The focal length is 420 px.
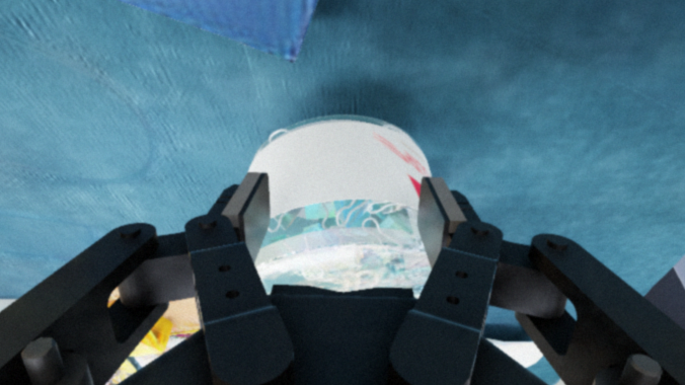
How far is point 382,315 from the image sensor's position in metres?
0.08

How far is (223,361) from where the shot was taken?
61 millimetres

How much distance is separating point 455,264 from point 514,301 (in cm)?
3.4

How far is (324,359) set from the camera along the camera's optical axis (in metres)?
0.07

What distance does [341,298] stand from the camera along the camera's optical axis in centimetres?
8.8

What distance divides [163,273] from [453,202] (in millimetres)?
87

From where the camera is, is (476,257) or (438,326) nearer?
(438,326)

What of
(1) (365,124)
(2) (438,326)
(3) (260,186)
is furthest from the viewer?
(1) (365,124)

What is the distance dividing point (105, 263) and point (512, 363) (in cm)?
8.7

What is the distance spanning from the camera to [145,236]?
0.349 feet

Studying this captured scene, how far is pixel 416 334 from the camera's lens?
2.62 inches

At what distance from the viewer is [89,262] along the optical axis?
0.10 meters

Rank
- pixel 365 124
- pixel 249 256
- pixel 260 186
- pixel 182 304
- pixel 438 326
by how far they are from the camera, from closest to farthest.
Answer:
pixel 438 326, pixel 249 256, pixel 260 186, pixel 365 124, pixel 182 304

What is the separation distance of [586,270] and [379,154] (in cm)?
9.4

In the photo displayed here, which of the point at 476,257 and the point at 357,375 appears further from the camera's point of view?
the point at 476,257

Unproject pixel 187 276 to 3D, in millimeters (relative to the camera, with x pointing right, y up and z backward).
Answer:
(-41, -22, -111)

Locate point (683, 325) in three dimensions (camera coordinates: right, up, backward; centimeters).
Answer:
(49.5, -19.3, -60.7)

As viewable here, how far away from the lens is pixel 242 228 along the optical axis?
0.12 meters

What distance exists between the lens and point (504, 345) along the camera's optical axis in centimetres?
42.9

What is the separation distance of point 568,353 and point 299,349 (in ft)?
0.21

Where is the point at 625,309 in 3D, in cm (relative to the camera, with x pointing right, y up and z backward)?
(5.7, -2.4, -8.5)

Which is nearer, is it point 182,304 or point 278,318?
point 278,318

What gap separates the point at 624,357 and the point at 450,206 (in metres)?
0.06
